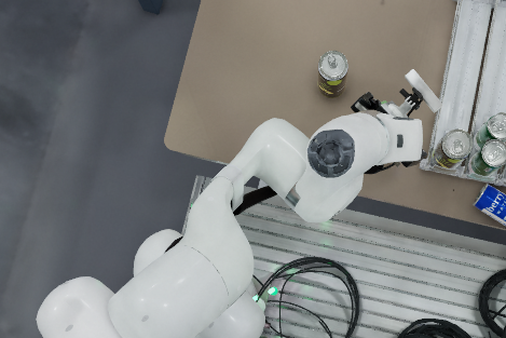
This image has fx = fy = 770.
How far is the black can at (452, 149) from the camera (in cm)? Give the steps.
Physical size ≈ 5.7 cm
Opposite edges: (441, 139), (463, 160)
Apparent size = √((463 − 441)² + (160 − 139)²) = 30 px
Depth = focal length × physical size / apparent size = 770 × 5.7 / 30 = 146.3 cm
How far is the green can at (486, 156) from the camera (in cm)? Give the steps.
Physical size ≈ 5.1 cm
Opposite edges: (479, 149), (498, 168)
Apparent size = √((498 − 479)² + (168 − 149)²) = 27 px
Depth = focal length × physical size / apparent size = 770 × 5.1 / 27 = 145.4 cm
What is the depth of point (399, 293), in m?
1.660
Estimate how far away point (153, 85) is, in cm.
251.8
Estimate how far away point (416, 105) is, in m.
1.225
